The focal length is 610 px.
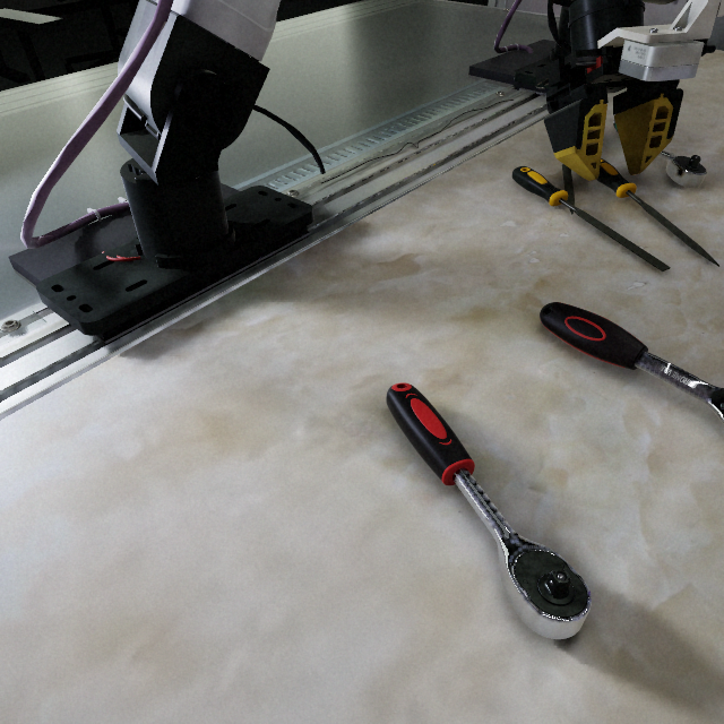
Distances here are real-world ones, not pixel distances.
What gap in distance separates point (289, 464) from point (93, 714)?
13.0 centimetres

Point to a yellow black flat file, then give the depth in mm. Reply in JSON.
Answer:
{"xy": [532, 182], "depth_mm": 528}

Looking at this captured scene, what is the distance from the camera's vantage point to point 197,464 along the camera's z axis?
31.0 cm

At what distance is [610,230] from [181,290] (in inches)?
12.72

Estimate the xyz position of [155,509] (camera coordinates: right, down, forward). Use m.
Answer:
(-0.097, 0.070, 0.290)

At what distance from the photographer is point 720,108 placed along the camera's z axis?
693 millimetres

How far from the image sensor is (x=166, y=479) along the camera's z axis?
0.304m

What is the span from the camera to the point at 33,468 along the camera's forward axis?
1.019ft

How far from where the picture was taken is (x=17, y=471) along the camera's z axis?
310mm

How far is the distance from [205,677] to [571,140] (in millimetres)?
473

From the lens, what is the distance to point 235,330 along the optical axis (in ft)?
1.296

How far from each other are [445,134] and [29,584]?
1.848 feet

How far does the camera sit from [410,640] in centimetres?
24.0

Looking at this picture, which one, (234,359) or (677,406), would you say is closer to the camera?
(677,406)

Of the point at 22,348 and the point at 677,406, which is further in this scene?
the point at 22,348

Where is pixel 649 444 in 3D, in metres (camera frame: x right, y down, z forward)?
(0.147, 0.042, 0.314)

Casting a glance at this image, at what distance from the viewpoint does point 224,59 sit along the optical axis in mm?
356

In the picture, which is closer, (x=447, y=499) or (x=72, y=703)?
(x=72, y=703)
